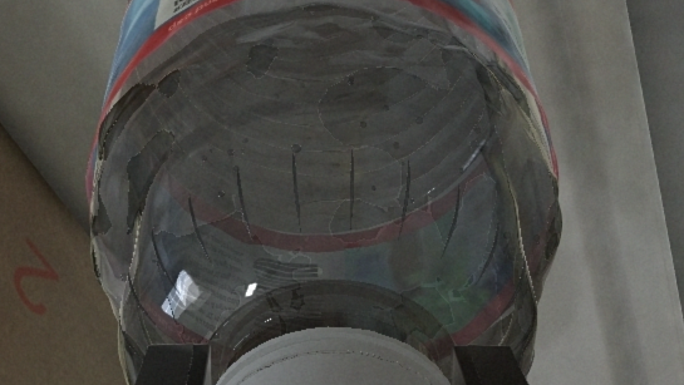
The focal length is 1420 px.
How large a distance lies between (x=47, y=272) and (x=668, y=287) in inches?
6.29

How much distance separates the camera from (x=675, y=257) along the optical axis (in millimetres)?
418

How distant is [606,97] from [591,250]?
44 millimetres

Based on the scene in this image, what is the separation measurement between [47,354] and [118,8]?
8.2cm

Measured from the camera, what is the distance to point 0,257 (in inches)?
12.41

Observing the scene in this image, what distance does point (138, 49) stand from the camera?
0.188m

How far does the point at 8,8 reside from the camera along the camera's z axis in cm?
33.0

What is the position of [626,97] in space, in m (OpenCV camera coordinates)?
(0.068, -0.023, 0.345)

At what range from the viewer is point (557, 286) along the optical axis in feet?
1.220

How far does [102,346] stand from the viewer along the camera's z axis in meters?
0.342

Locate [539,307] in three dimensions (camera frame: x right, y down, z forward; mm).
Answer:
(52, 30, 375)

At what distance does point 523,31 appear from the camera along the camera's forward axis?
0.336 meters

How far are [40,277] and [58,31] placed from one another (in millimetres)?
58

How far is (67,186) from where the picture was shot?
354 millimetres

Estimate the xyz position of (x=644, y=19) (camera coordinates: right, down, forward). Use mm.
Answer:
(80, -46, 380)

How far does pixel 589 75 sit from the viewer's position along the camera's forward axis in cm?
34.2

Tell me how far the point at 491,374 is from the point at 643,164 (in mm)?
217

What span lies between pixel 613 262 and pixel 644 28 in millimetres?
63
